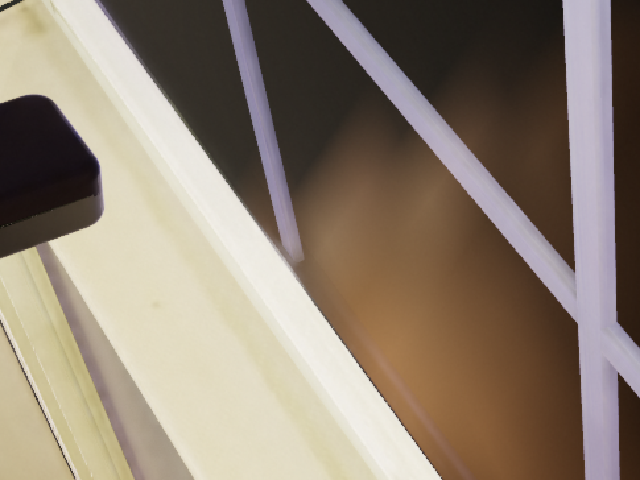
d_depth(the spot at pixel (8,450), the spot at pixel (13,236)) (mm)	1467
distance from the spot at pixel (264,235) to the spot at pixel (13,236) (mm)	682
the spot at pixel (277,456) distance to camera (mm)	954
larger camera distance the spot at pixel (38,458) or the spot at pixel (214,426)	spot at pixel (38,458)
